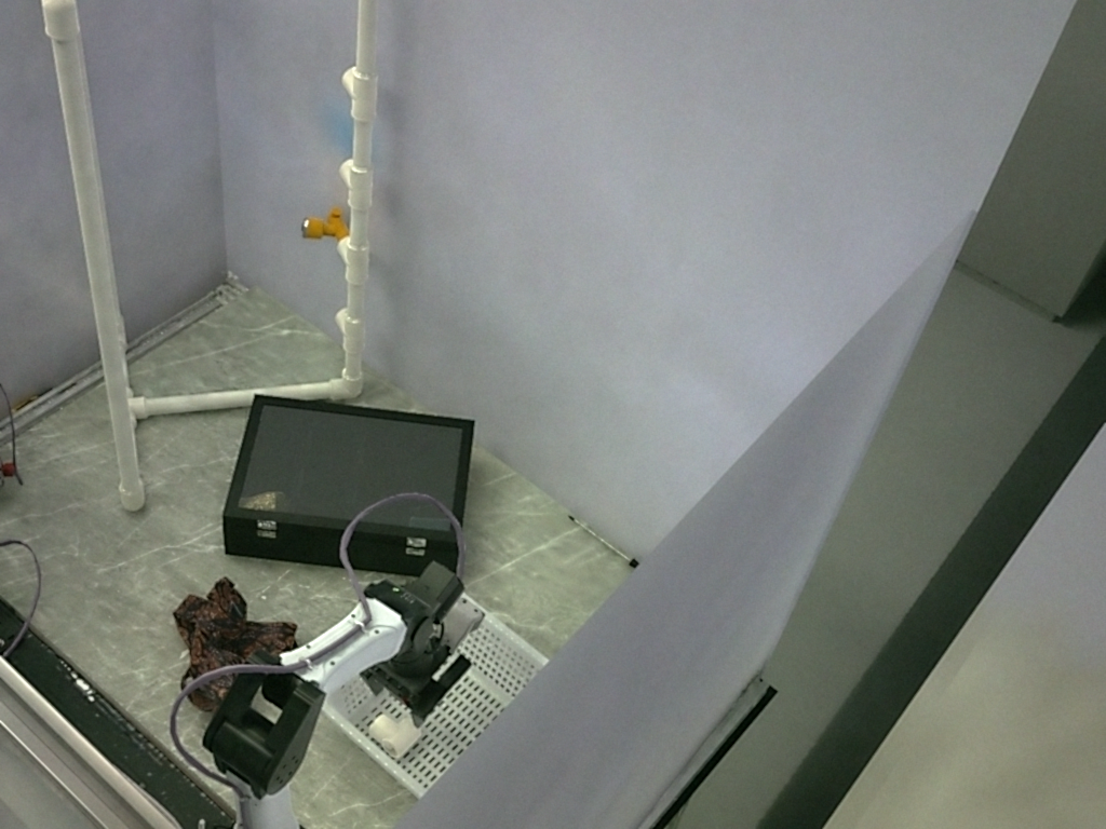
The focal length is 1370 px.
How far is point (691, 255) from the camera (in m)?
1.733
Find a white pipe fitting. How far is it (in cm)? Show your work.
Pixel: (394, 741)
Edges: (379, 715), (410, 746)
Size in pixels = sqrt((410 - 379)**2 + (746 - 715)**2) = 44 px
Real size ~ 5.9 cm
Distance from the camera = focal length * real size / size in pixels = 1370 * 5.9 / 44 = 183.7 cm
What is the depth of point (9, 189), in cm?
198.8
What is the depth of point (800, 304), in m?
1.660
